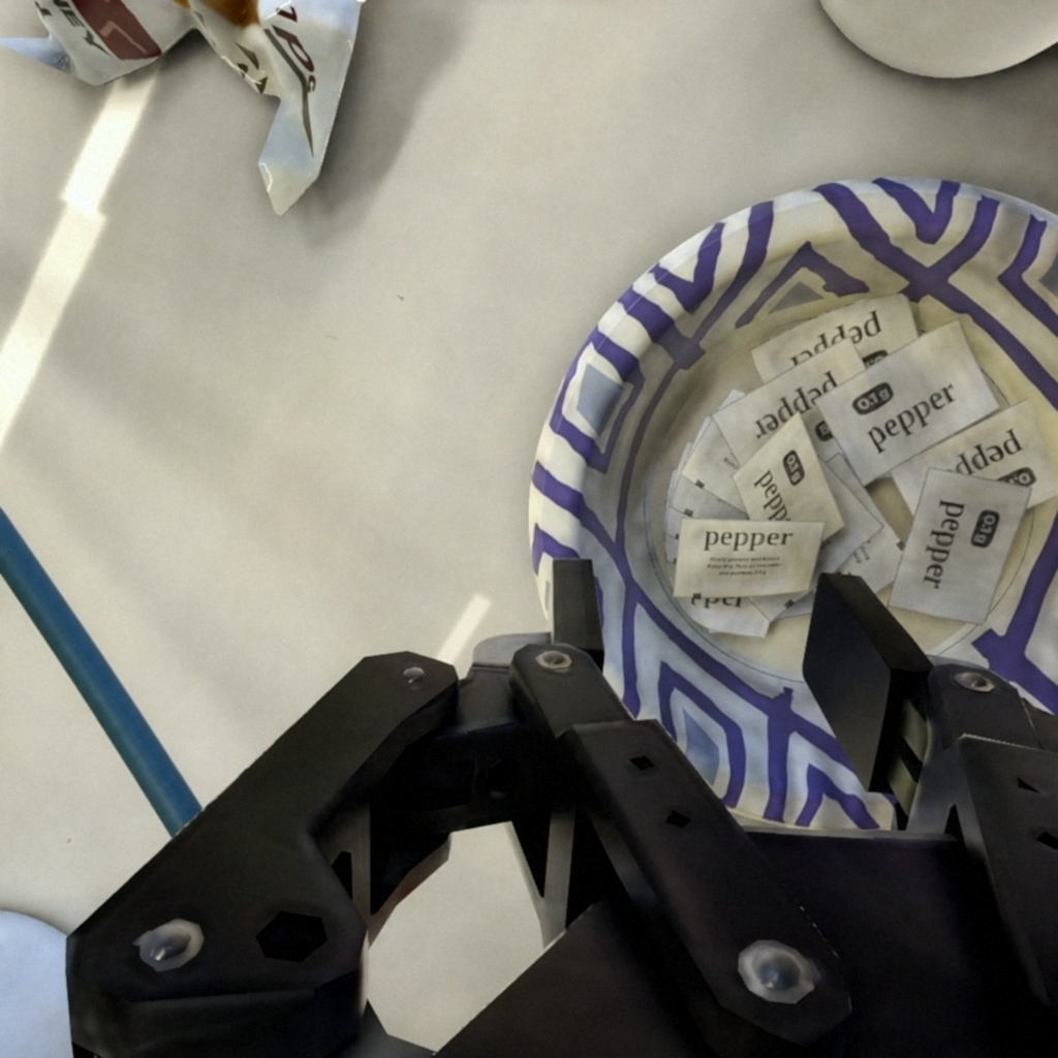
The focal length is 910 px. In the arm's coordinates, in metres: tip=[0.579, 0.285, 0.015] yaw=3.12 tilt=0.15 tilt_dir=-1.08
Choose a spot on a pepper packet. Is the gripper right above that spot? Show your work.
Pepper packet: pixel (756, 560)
Where the gripper would land: (667, 533)
Offset right in the image ≈ 0.022 m
Offset up in the image ≈ -0.005 m
Image right, in the arm's axes = (cos(yaw), sin(yaw)) = (cos(3.12), sin(3.12)) = (-1.000, 0.022)
Image up, in the arm's axes = (-sin(yaw), cos(yaw)) = (-0.022, -1.000)
Move = offset right × image right + offset up × image up = 0.022 × (-1.000, 0.022) + (-0.005) × (-0.022, -1.000) = (-0.022, 0.005) m
Goal = tip + move = (0.579, 0.285) + (-0.022, 0.005) = (0.557, 0.290) m
Distance to move = √((-0.022)² + 0.005²) = 0.023 m
Lined up (within 0.02 m)? 0.023 ≥ 0.02, so no
